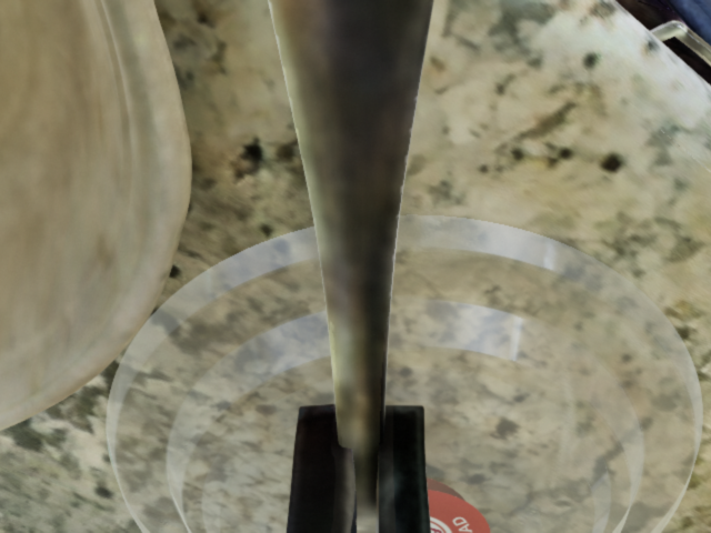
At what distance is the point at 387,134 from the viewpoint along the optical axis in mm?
83

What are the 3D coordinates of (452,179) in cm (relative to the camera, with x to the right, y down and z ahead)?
(2.8, -2.5, 23.9)

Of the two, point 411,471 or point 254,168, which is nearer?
point 411,471

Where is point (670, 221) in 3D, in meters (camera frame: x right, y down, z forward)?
(0.095, -0.014, 0.247)

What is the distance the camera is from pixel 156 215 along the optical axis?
17.7 cm

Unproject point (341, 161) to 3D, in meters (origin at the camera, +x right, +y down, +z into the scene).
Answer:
(-0.001, -0.011, 0.085)

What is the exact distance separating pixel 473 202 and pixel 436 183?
0.043 feet

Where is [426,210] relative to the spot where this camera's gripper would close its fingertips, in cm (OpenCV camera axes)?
(2.0, -4.5, 11.9)

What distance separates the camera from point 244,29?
0.703 feet

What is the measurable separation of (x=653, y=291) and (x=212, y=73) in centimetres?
15.1

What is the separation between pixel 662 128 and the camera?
0.751 ft

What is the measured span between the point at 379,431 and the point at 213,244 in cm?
15.3

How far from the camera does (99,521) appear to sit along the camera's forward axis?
0.333 m

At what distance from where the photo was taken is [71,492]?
323mm

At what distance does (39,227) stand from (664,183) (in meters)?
0.177

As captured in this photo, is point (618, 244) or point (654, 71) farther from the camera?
point (618, 244)

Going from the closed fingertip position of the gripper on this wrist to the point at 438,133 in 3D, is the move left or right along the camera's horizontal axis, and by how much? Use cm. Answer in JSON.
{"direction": "right", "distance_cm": 2.2}

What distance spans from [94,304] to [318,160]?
130mm

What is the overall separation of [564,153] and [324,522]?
159mm

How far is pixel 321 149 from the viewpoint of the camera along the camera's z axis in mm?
84

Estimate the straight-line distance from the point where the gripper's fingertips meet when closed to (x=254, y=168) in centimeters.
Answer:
12.8

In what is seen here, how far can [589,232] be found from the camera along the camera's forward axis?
24.9 cm

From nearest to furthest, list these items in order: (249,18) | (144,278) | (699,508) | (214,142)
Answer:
(144,278) → (249,18) → (214,142) → (699,508)

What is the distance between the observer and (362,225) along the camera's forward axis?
91 mm

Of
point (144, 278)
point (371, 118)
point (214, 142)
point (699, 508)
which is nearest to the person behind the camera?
point (371, 118)

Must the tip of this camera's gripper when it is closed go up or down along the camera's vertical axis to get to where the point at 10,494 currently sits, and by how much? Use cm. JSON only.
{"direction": "down", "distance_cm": 6.0}

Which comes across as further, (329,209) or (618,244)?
(618,244)
